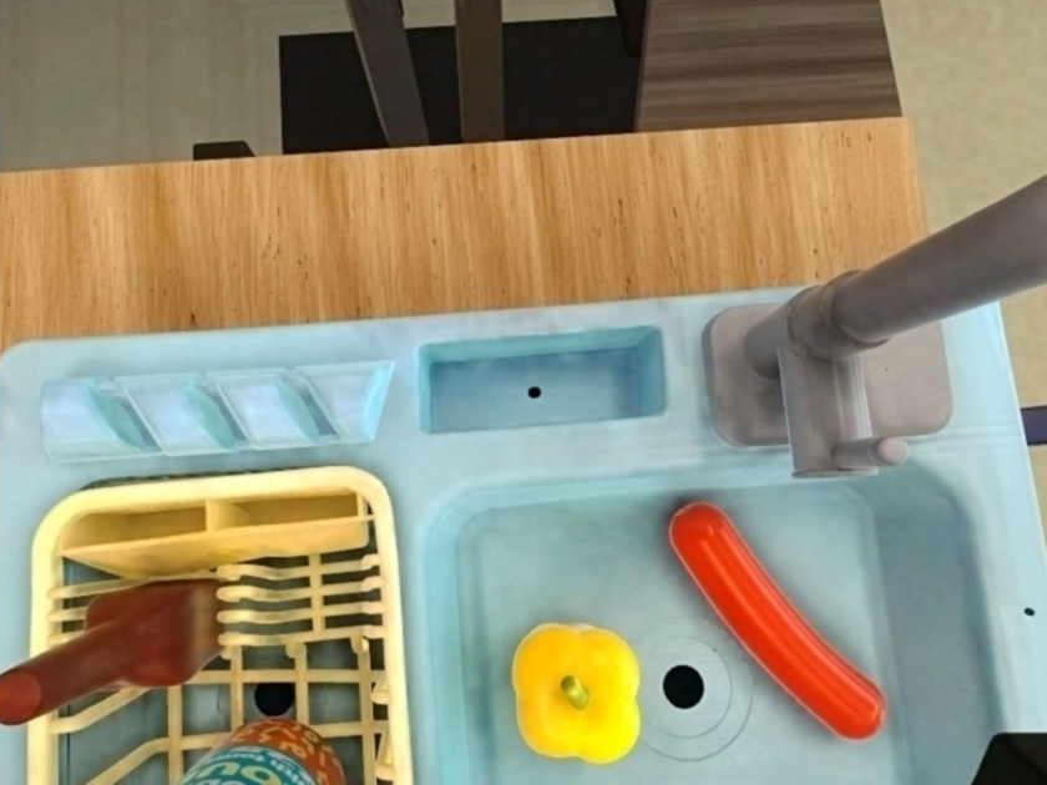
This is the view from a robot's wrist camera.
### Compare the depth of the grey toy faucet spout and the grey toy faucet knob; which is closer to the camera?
grey toy faucet spout

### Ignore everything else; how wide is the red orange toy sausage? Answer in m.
0.026

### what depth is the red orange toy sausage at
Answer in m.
0.292

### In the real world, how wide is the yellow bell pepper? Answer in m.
0.043

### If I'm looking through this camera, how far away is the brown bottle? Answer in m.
0.247

